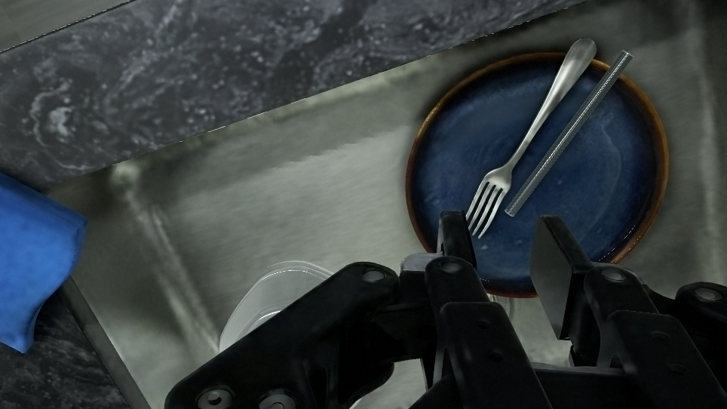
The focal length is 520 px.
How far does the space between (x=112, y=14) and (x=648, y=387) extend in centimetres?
33.4

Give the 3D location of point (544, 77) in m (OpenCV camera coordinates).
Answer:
(0.150, -0.105, 0.432)

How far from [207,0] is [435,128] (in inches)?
8.55

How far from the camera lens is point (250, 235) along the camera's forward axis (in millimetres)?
509

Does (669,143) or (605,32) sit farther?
(669,143)

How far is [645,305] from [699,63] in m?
0.409

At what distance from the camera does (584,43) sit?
0.407m

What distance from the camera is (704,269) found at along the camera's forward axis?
496mm

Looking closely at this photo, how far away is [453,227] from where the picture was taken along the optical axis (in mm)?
151

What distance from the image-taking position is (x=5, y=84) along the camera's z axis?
332mm

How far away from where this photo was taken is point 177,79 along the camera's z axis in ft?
1.068

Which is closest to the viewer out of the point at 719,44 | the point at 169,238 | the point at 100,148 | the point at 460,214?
the point at 460,214

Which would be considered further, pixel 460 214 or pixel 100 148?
pixel 100 148

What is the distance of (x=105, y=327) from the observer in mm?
424

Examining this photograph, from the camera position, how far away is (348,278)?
4.59 inches

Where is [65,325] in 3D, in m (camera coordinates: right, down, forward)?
(-0.222, 0.090, 0.394)

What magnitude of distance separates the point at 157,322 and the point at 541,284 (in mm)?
421
